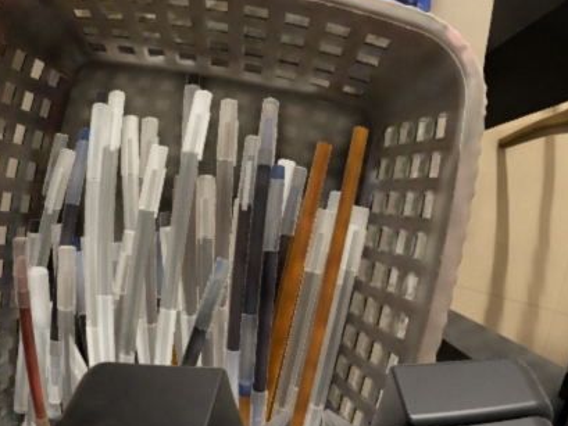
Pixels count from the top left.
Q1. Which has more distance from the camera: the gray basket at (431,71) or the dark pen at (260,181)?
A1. The dark pen.

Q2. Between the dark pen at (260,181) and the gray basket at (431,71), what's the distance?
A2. Approx. 89 millimetres.

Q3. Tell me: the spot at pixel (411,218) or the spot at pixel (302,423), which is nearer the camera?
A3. The spot at pixel (411,218).

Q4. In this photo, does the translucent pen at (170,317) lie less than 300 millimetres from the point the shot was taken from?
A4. Yes.

